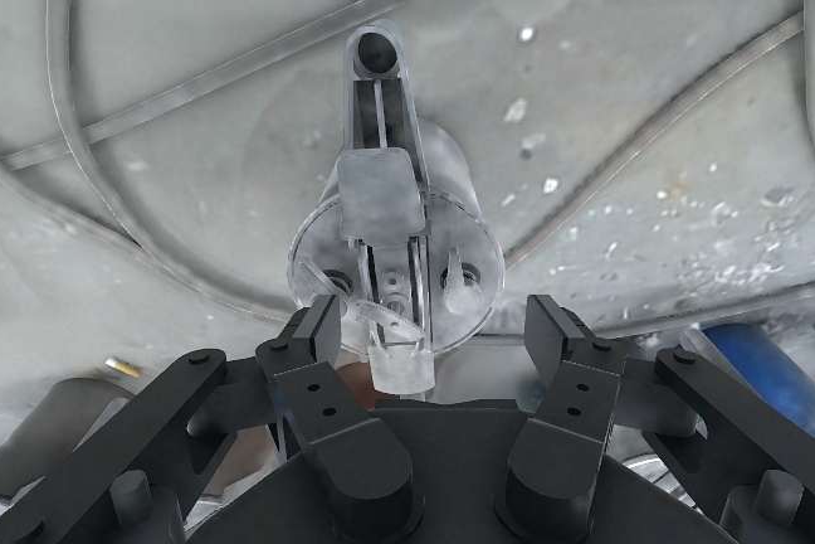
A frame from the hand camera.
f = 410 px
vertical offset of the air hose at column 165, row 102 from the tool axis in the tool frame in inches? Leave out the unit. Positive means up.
3

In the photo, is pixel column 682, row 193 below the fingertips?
no

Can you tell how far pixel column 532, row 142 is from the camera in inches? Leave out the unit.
12

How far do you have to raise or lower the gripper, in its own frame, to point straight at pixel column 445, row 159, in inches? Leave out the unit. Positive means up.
2

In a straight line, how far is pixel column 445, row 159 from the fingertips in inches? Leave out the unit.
5

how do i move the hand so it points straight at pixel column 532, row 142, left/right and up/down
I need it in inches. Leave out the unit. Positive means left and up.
-3, 2

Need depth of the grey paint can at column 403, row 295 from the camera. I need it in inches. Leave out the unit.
8

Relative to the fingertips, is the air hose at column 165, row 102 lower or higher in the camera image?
higher

